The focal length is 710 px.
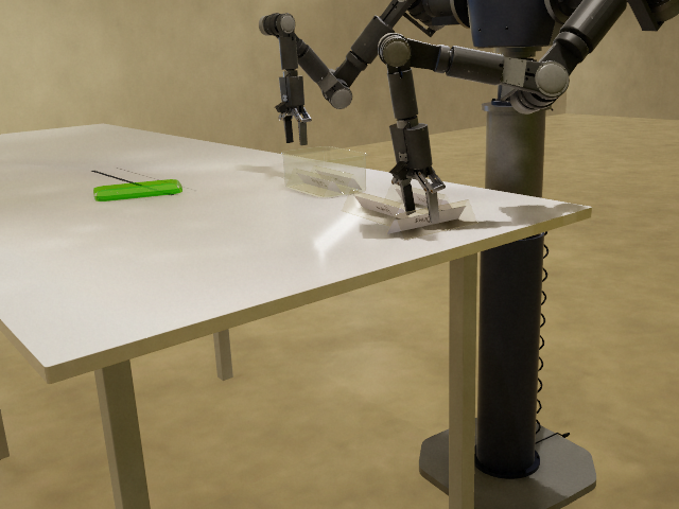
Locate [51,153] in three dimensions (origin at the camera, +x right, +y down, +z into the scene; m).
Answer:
(-1.161, -0.408, 2.883)

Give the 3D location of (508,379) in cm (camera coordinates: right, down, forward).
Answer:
(49.5, 36.5, 209.1)

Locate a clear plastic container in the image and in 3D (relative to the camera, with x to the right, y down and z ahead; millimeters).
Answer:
[348,167], at (23, -226, 1845)

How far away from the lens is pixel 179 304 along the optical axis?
1.127 m

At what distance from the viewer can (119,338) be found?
100.5cm

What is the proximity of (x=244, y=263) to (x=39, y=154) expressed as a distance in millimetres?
1899

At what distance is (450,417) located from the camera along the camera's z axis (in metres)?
1.885

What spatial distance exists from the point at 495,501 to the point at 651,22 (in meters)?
1.341

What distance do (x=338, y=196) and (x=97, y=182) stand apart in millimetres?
820

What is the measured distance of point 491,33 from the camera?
1.851 m

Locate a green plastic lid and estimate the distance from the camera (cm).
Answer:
[107, 194], 198.9 cm

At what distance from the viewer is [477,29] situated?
6.201ft

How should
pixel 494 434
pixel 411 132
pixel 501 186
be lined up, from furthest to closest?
pixel 494 434
pixel 501 186
pixel 411 132

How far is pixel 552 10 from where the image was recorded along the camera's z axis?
1.706 meters

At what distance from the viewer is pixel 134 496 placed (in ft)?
4.247

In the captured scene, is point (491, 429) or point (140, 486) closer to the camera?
point (140, 486)

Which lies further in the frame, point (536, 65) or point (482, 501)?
point (482, 501)

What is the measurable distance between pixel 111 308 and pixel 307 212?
662 mm

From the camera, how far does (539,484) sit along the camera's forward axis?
7.012ft
